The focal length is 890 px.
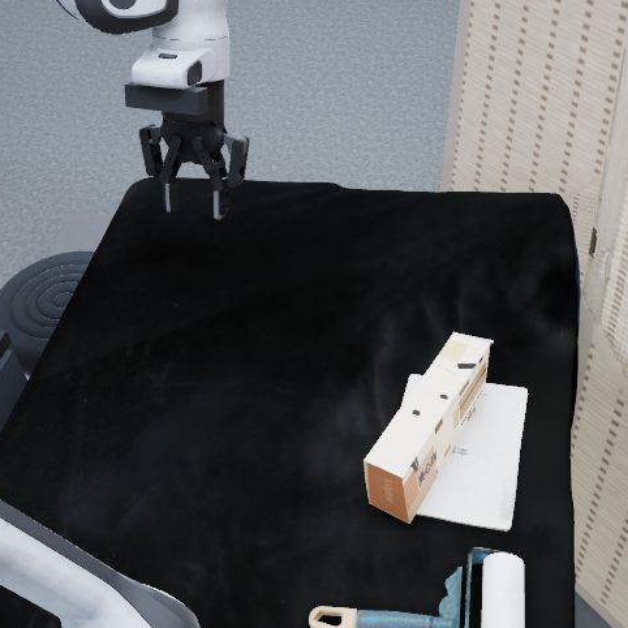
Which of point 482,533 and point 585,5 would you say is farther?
point 585,5

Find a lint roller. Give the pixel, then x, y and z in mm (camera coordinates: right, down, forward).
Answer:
(506,580), at (195, 270, 907)

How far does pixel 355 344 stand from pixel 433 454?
9.64 inches

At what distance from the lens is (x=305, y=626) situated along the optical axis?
36.83 inches

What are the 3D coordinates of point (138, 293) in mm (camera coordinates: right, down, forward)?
(-261, -30, 1327)

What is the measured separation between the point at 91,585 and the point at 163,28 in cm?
63.7

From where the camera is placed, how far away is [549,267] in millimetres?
1266

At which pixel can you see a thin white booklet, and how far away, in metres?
(481, 446), 1.074 metres

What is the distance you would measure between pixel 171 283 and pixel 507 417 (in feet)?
1.764

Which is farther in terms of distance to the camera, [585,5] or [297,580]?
[585,5]

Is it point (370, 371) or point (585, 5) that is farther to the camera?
point (585, 5)

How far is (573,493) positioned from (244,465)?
0.688m

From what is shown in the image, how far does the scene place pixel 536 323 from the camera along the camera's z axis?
3.944ft

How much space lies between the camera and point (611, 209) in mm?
1111

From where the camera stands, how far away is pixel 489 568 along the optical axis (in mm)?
925

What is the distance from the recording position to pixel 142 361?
4.029 feet

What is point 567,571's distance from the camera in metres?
0.951

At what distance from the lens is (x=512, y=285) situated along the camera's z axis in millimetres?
1261

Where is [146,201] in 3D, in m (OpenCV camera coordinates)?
(-0.279, -0.188, 1.488)
